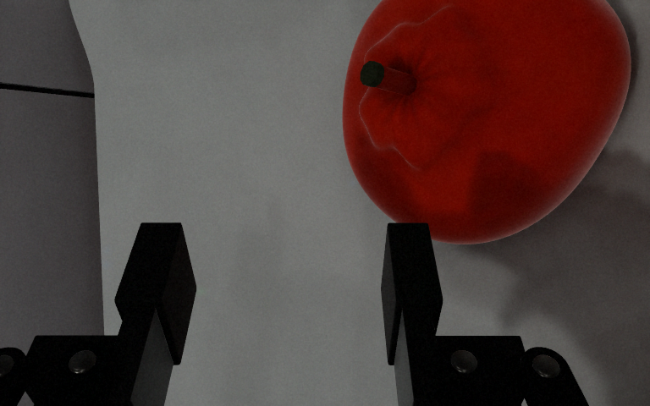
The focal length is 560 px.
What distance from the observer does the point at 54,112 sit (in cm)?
34.6

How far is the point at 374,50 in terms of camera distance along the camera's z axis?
14.1cm

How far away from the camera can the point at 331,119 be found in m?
0.239

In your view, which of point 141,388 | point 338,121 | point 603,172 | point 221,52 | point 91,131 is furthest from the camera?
point 91,131

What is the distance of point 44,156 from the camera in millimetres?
341

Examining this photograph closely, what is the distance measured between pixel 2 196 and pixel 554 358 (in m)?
0.329

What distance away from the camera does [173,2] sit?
292 mm

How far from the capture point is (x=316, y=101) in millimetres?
243

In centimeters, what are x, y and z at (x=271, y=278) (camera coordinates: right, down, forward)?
(-2.5, 3.5, 26.4)

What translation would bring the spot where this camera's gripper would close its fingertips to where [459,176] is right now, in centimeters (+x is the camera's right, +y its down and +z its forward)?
(4.1, -1.7, 4.3)

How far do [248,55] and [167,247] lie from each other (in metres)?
0.191

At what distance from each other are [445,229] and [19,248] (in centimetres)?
27.6

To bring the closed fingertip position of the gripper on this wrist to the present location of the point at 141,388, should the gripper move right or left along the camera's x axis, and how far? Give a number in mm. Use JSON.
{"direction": "left", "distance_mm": 18}

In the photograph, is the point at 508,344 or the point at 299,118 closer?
the point at 508,344

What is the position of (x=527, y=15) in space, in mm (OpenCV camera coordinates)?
(47, -44, 132)

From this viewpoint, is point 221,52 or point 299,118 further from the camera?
point 221,52

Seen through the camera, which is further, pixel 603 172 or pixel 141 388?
pixel 603 172

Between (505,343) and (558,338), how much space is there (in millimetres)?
127

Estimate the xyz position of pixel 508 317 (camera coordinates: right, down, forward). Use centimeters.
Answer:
(6.5, 4.1, 20.0)

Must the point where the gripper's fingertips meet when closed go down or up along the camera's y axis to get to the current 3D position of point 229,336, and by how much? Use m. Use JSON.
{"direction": "down", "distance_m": 0.057}

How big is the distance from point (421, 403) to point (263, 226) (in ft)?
0.650

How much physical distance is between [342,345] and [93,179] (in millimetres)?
216

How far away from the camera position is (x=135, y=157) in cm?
31.7

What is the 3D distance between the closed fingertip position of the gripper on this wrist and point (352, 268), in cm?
14.1

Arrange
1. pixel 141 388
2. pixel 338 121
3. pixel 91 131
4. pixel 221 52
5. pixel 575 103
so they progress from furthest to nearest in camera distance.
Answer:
pixel 91 131 > pixel 221 52 > pixel 338 121 > pixel 575 103 > pixel 141 388

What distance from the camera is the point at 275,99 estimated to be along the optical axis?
256 mm

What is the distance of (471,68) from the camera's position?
12.8 centimetres
